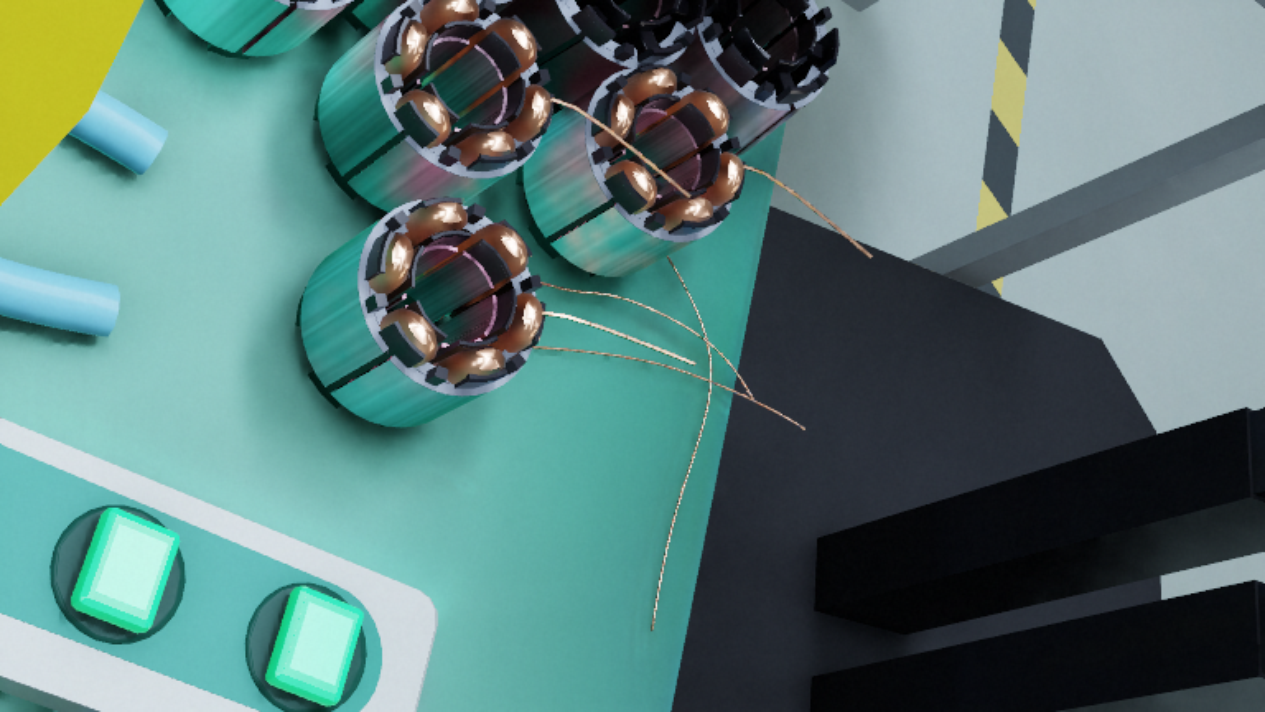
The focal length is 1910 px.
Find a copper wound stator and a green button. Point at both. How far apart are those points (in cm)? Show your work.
Copper wound stator: pixel (465, 266), depth ~ 35.4 cm
Green button: pixel (121, 554), depth ~ 31.1 cm
Difference across the image ~ 7.2 cm
Depth difference = 35.4 - 31.1 = 4.3 cm
Distance = sqrt(difference across the image**2 + depth difference**2) = sqrt(7.2**2 + 4.3**2) = 8.4 cm
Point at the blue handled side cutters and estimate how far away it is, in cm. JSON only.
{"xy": [83, 297], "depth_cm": 32.6}
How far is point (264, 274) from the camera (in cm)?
35.8
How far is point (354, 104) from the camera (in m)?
0.36
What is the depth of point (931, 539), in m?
1.18
